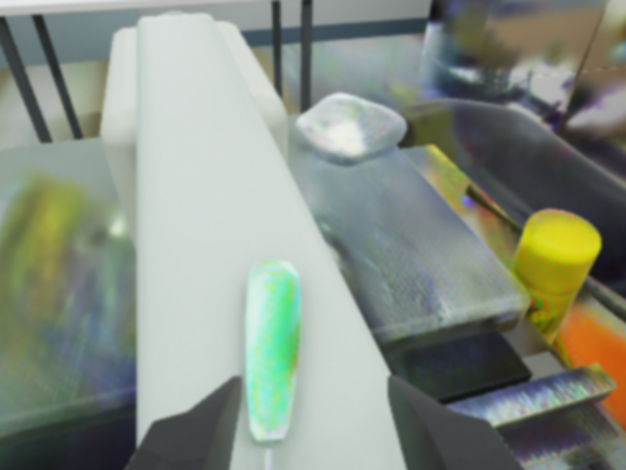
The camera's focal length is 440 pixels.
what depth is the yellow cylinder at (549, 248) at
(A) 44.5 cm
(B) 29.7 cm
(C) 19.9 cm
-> A
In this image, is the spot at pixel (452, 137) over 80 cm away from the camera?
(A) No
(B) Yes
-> B
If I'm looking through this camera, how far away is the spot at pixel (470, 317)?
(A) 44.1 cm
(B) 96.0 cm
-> A
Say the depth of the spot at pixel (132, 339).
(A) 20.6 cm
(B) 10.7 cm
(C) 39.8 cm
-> C
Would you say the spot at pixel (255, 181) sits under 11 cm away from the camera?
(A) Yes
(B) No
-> B
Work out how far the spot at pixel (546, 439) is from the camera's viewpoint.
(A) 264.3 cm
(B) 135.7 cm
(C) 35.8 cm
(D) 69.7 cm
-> C
